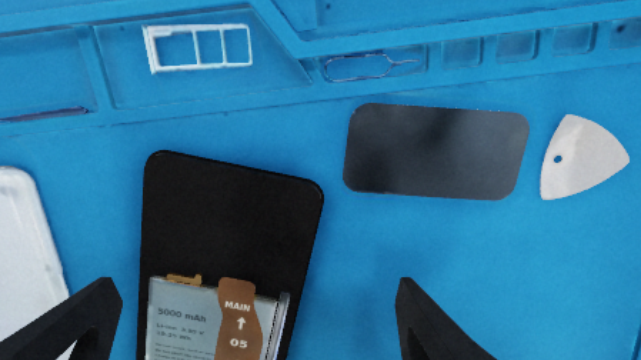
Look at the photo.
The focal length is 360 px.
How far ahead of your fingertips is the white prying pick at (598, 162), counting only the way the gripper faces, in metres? That'd be 0.045 m.
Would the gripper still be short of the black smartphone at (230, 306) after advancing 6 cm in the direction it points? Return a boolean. False
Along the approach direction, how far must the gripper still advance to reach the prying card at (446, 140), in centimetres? I'd say 4.9 cm.
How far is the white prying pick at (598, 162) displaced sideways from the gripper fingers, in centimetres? Probably 13.1 cm right.
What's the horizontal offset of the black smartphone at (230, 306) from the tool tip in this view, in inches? Something like 0.7 in left.
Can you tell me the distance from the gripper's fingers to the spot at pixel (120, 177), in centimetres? 8.0 cm from the fingertips.
